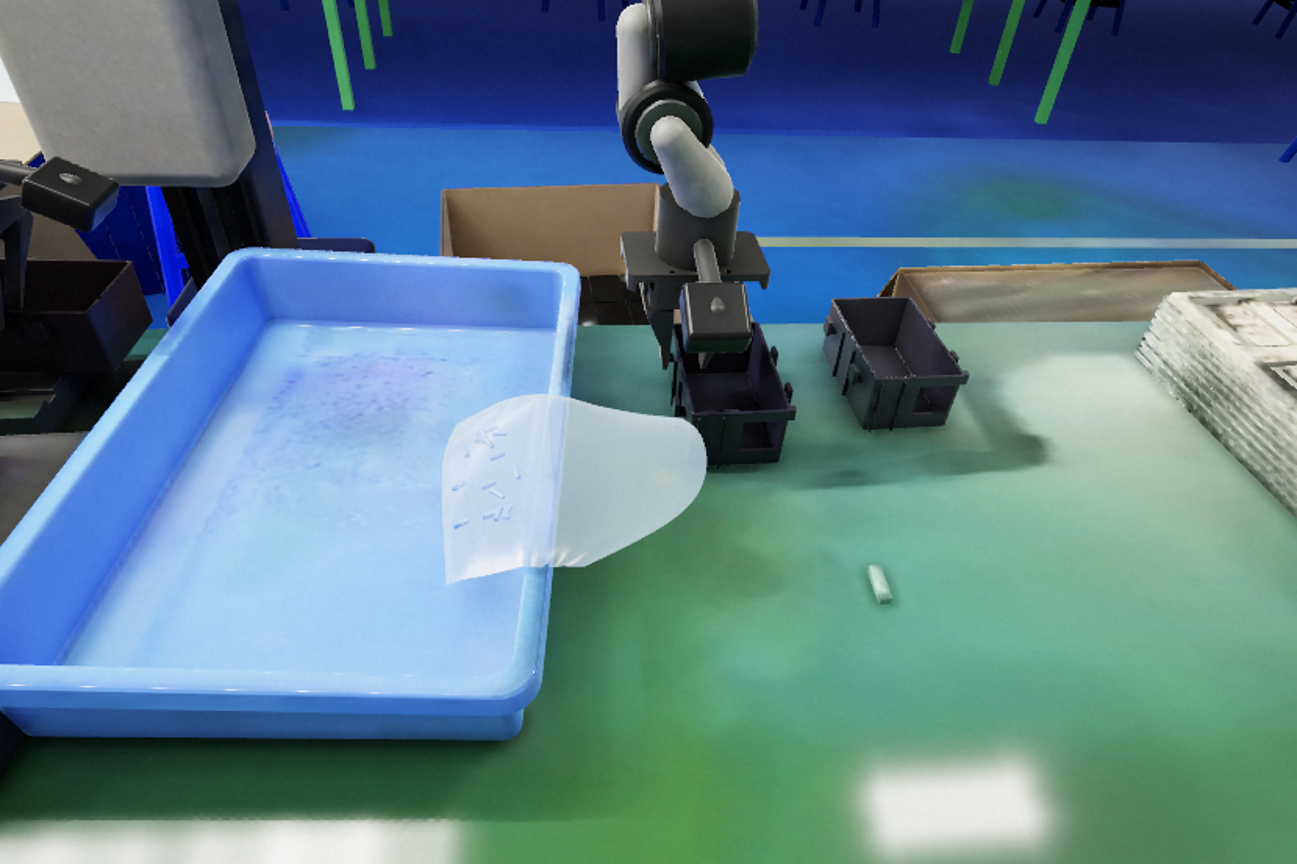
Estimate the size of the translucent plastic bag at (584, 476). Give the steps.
True span ~ 18.1 cm
Edges: (442, 496), (705, 460)
Span in pixels = sqrt((705 - 442)**2 + (496 - 460)**2) = 265 px
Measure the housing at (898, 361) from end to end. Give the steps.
True span ~ 11.4 cm
Edges: (829, 367), (959, 357)
Span in pixels = sqrt((959 - 829)**2 + (367 - 357)**2) = 130 px
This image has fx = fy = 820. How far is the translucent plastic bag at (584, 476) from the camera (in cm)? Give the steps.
Distance = focal length * true span / span in pixels = 820 * 18.1 / 265 = 56.0 cm
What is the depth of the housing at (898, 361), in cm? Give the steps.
Distance = focal length * true span / span in pixels = 820 * 11.4 / 130 = 71.9 cm
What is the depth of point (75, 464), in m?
0.51
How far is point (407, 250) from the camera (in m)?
2.40
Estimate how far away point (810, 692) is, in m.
0.50
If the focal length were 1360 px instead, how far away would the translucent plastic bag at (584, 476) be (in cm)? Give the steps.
Distance = focal length * true span / span in pixels = 1360 * 18.1 / 265 = 92.9 cm
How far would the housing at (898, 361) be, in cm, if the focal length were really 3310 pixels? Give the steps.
Distance = focal length * true span / span in pixels = 3310 * 11.4 / 130 = 290.3 cm
